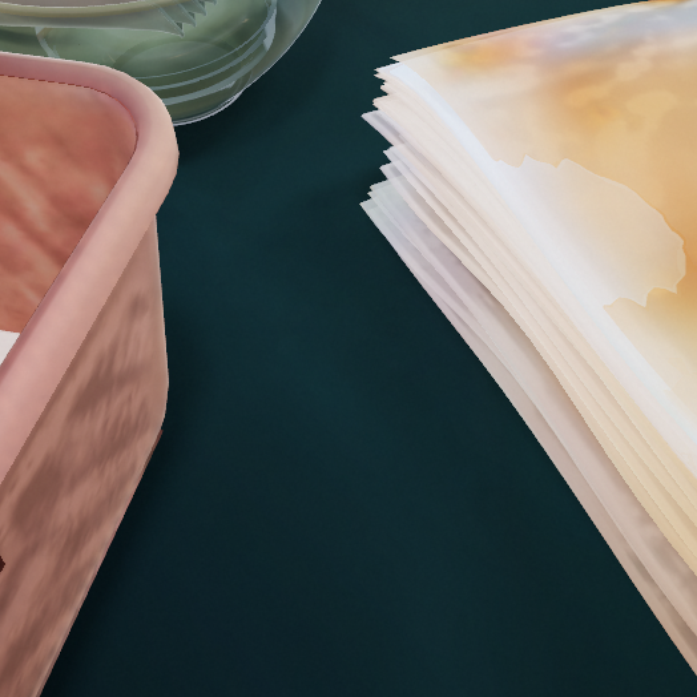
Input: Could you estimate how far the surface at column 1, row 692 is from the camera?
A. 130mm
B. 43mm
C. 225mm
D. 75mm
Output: A
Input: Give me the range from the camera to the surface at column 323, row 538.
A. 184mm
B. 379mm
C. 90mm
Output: A
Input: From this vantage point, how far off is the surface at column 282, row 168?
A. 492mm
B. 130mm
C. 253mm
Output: C
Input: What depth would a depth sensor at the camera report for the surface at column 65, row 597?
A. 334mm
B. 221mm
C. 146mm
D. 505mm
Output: C
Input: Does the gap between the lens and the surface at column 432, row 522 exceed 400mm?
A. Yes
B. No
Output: B
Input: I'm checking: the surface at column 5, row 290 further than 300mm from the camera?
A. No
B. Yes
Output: A
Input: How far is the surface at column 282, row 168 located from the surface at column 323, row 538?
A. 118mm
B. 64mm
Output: A
